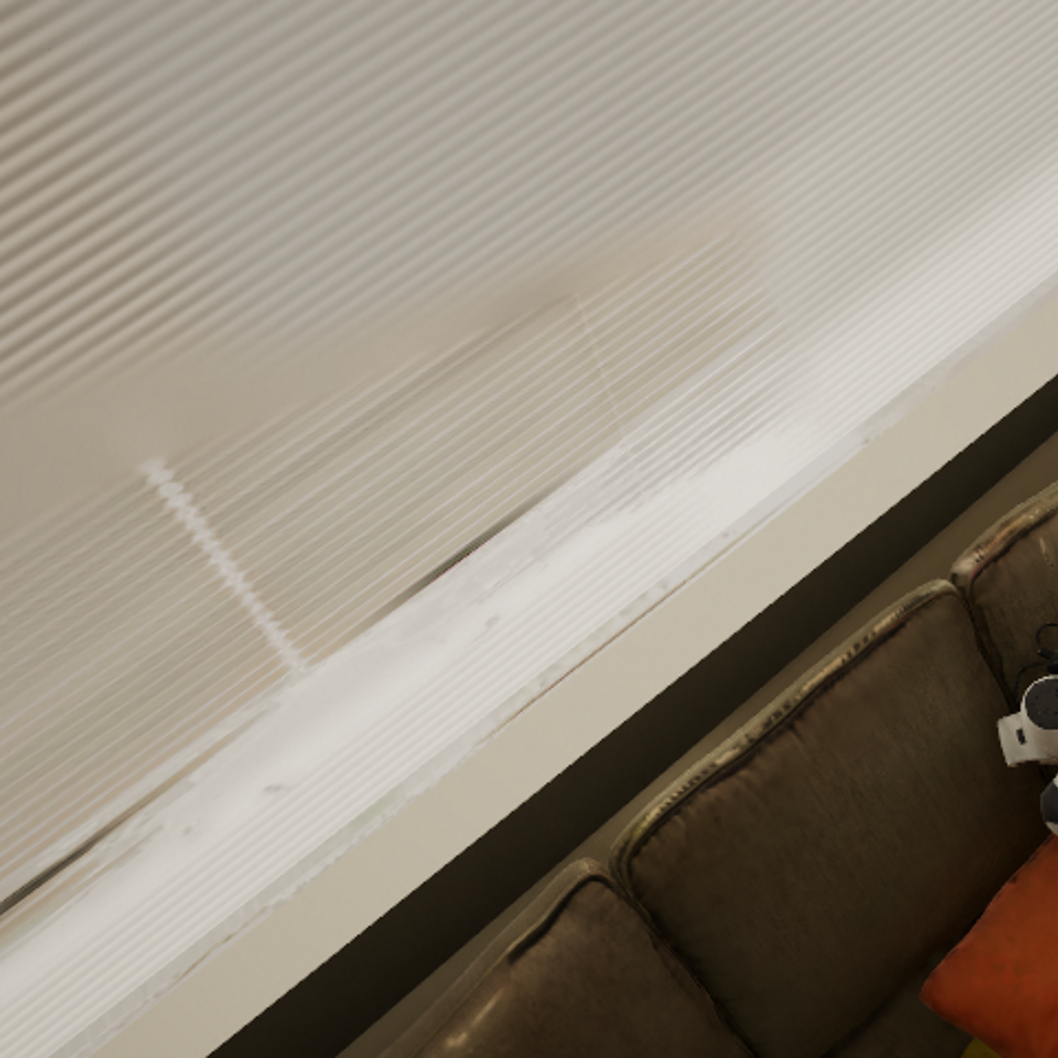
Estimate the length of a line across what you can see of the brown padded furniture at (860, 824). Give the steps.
Real span ≈ 57.3 cm
Edge pixels: (691, 965), (1007, 702)
Apparent span = sqrt((1007 - 691)^2 + (965 - 702)^2) = 411 px
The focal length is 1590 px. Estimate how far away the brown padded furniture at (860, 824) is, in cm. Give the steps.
Distance from the camera = focal length * real span / apparent span = 1590 * 57.3 / 411 = 221.7 cm
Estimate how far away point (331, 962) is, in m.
2.337
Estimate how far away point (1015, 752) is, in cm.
211.6
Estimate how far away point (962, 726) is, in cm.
219.1
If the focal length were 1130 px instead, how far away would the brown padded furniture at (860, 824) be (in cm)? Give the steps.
Distance from the camera = focal length * real span / apparent span = 1130 * 57.3 / 411 = 157.5 cm
